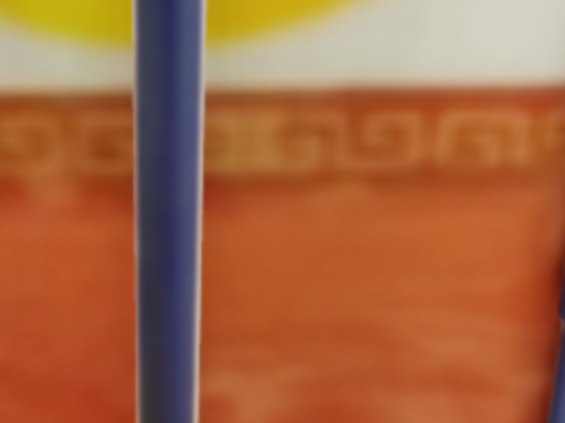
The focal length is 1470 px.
range to pixel (368,78):
10.8 cm.
pixel (53,53) depth (from camera):
10.5 cm.
distance camera to pixel (486,184):
11.3 cm.
pixel (337,288) depth value:
11.8 cm.
depth to pixel (490,338):
12.2 cm.
lens-to-pixel (246,223) distance:
11.4 cm.
Euclidean pixel (486,184)–pixel (337,288):
1.5 cm.
pixel (368,78)–pixel (246,223) distance:
1.5 cm.
